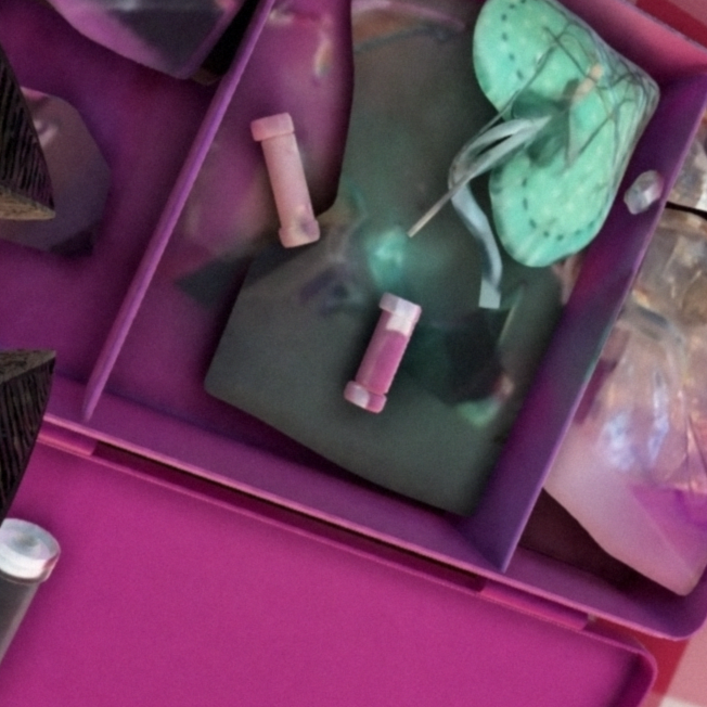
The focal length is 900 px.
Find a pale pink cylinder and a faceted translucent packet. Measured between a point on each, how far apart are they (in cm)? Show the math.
Pale pink cylinder: at (280, 164), depth ≈ 27.2 cm
Faceted translucent packet: at (148, 12), depth ≈ 23.6 cm
Gap in the image plane ≈ 4.8 cm
Depth gap = 27.2 − 23.6 = 3.6 cm
Total distance = √(gap in the image plane² + depth gap²) = √(4.8² + 3.6²) = 6.0 cm
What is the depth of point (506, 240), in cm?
25.8
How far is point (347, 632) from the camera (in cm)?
28.8
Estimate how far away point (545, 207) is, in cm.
25.8
